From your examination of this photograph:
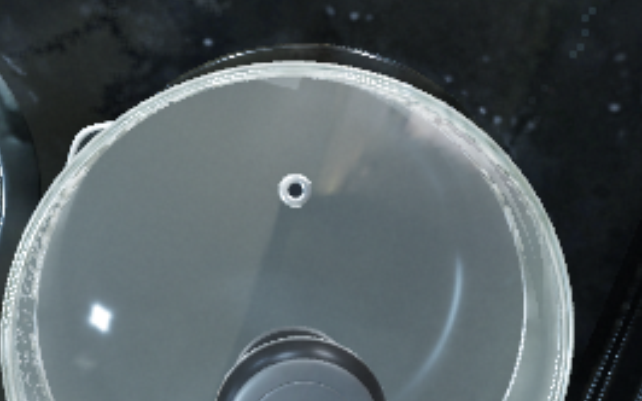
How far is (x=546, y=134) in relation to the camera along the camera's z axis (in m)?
0.365

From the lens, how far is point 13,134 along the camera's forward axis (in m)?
0.318

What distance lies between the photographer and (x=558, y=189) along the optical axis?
14.65 inches

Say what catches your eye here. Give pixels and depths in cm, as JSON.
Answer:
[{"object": "glass lid", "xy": [346, 216], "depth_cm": 22.8}]

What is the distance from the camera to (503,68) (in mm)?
355

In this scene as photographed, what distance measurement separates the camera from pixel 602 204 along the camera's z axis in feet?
1.238

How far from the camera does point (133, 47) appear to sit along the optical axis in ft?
1.060

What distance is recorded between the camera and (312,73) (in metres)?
0.230

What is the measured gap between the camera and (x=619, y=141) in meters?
0.372
